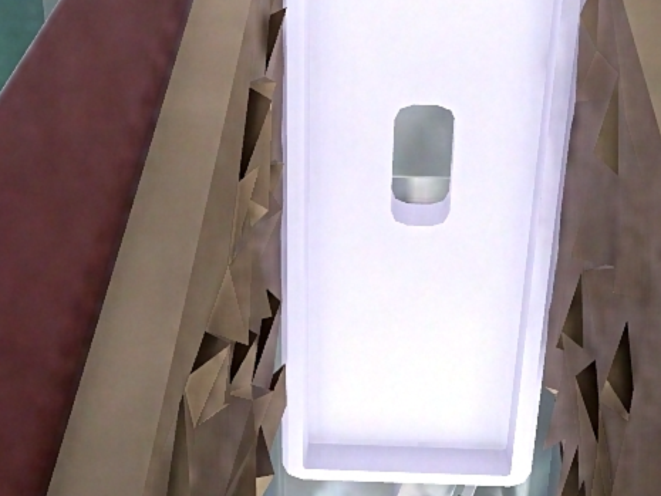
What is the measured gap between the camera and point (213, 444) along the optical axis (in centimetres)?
4.6

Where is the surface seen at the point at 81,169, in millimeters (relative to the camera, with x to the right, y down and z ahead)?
(-7, -2, 46)

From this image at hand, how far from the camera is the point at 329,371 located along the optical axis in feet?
0.262

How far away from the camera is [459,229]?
0.244 ft

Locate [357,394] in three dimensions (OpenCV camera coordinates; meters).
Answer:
(0.001, 0.007, 0.081)

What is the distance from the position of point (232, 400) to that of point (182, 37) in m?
0.012

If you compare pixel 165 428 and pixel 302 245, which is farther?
pixel 302 245

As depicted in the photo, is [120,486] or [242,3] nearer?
[120,486]

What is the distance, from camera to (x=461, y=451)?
0.271 feet

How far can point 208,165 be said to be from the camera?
48 mm

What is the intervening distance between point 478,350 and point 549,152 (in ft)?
0.042

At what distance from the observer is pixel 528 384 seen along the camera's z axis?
78 mm

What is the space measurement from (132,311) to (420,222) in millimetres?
35

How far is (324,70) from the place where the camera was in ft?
0.228

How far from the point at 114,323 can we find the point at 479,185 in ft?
0.113

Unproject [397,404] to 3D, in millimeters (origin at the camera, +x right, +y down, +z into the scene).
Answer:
(3, 7, 81)

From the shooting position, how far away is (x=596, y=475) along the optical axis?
0.185 ft

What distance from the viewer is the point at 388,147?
7.2 cm

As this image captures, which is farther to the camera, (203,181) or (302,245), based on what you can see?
(302,245)

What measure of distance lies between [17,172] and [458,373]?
0.124 ft
